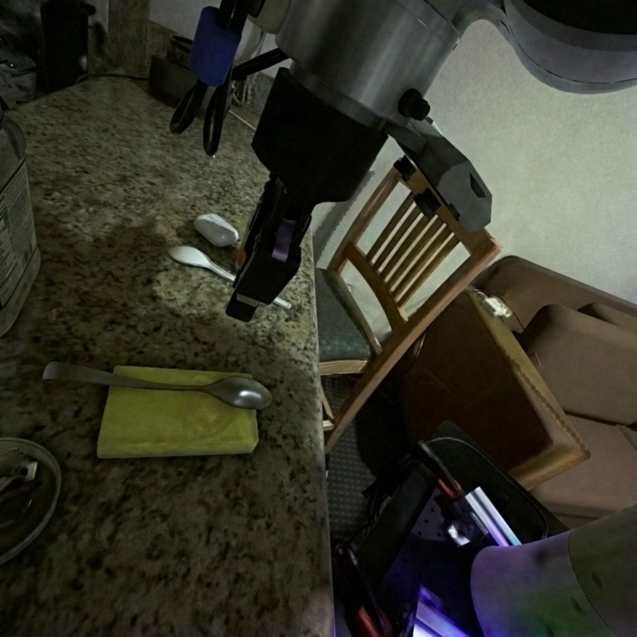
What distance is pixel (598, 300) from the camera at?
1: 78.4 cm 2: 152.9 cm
2
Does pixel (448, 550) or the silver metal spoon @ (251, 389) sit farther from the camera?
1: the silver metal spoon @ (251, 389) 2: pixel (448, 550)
2
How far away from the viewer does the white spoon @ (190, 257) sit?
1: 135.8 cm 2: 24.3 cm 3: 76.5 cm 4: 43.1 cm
4
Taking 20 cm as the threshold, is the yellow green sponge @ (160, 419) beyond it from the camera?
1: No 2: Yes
2
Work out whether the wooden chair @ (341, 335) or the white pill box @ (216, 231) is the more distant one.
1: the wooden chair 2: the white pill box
1
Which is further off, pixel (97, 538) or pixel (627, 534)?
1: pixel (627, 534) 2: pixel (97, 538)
1
